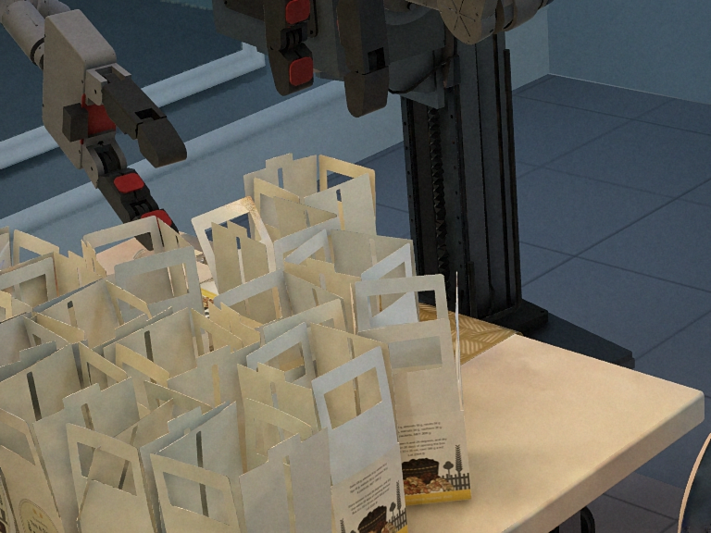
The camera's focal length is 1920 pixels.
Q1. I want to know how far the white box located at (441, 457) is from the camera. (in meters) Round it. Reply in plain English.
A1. Looking through the camera, the white box located at (441, 457) is about 1.9 metres away.

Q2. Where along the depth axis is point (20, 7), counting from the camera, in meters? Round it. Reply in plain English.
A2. From where the picture was taken, point (20, 7) is about 2.5 metres away.

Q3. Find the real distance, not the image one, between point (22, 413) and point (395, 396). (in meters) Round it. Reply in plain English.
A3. Between point (22, 413) and point (395, 396), the distance is 0.4 metres.

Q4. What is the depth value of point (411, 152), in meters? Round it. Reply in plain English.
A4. The depth at point (411, 152) is 2.9 metres.

